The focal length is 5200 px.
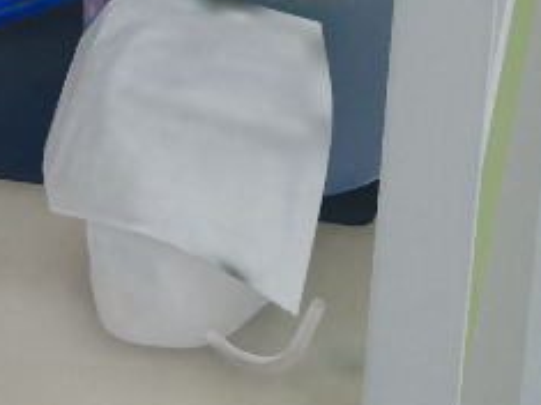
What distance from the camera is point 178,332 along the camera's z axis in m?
2.00

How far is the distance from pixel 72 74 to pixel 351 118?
0.380 feet

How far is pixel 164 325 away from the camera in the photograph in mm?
1995

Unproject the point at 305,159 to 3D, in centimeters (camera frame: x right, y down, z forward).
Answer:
(1.3, -1.6, 195.1)

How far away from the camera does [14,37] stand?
2.17 metres

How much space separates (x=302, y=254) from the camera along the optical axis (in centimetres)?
193.1

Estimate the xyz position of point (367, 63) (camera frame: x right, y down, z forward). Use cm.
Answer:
(3.8, -5.5, 205.1)

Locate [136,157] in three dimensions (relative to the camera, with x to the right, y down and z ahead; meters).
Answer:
(-0.050, -0.017, 1.960)

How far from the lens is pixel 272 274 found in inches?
75.93

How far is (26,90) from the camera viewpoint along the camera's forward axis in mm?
2136

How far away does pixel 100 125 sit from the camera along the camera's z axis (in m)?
1.98

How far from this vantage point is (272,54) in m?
1.98

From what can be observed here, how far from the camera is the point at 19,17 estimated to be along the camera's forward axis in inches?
85.30
